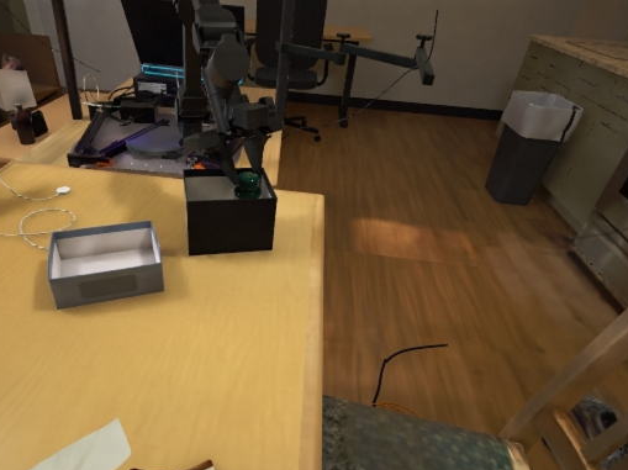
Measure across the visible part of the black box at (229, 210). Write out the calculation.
True size ≈ 15.2 cm
Edge pixels: (185, 212), (276, 208)
Apparent size = √((276 - 185)² + (212 - 208)²) = 91 px
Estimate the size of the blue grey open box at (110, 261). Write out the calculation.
True size ≈ 16.5 cm
Edge pixels: (48, 272), (160, 253)
Apparent size = √((160 - 48)² + (272 - 253)²) = 114 px
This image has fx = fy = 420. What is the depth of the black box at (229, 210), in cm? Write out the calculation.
Depth = focal length · true size / apparent size = 420 · 15.2 / 91 = 70.2 cm
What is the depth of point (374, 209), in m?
2.511
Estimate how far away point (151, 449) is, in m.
0.446
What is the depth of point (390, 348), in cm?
160.6
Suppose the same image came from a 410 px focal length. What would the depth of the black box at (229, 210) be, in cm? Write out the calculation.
Depth = focal length · true size / apparent size = 410 · 15.2 / 91 = 68.5 cm
